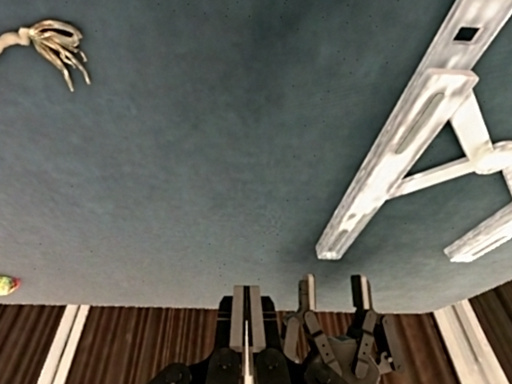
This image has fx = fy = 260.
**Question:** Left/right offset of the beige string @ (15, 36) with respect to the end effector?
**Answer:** 124 mm left

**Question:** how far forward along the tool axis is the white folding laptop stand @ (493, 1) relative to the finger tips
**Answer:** 72 mm

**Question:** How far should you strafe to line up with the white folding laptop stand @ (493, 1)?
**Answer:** 120 mm right

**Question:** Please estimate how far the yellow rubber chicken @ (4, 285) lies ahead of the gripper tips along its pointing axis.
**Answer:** 190 mm

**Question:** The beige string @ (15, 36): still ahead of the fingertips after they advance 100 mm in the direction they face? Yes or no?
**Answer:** no

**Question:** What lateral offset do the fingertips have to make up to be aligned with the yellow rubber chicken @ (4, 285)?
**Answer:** 364 mm left

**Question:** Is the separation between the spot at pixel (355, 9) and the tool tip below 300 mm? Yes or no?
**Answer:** yes

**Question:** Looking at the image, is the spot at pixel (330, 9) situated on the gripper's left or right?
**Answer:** right

